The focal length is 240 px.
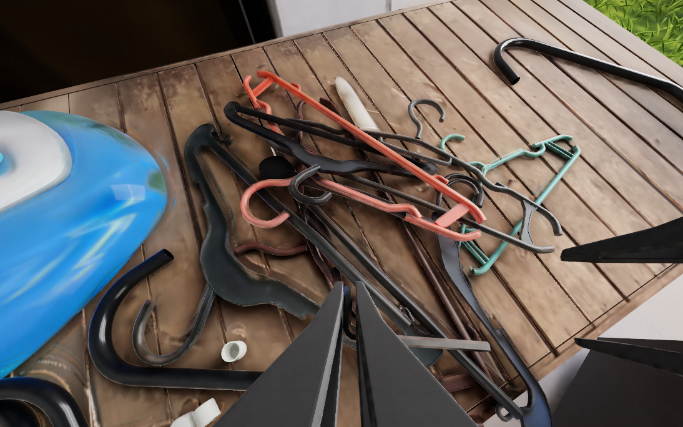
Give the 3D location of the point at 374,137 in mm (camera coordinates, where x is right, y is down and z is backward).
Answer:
(45, -88, -284)

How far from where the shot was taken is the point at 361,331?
67 millimetres

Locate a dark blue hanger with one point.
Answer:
[533,416]

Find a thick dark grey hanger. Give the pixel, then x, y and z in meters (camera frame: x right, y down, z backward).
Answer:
(219, 268), at (-0.104, 0.050, -0.221)

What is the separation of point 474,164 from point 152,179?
0.342 metres

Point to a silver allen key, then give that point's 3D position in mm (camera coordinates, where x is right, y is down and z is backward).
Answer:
(457, 344), at (53, 59, -98)

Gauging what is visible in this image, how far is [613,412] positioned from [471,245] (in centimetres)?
40.0

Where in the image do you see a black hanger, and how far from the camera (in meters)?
(313, 162), 0.244 meters

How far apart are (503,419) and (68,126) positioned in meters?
0.456

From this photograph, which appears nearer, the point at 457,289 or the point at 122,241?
the point at 457,289

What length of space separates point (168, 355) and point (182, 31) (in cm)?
59.4

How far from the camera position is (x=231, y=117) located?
0.274 m

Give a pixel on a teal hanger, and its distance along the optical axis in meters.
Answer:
[541, 198], 0.241 meters

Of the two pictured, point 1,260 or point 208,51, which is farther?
point 208,51

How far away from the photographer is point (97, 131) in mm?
268

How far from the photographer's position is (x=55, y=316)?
8.21 inches

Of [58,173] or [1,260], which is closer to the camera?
[1,260]

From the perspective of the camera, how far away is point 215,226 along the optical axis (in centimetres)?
24.1

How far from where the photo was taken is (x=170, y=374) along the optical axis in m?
0.187

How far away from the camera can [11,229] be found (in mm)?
202

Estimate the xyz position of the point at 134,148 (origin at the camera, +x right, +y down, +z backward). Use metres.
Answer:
(-0.207, -0.064, -0.273)

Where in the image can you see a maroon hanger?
(408, 235)

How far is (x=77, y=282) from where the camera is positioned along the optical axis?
214 millimetres
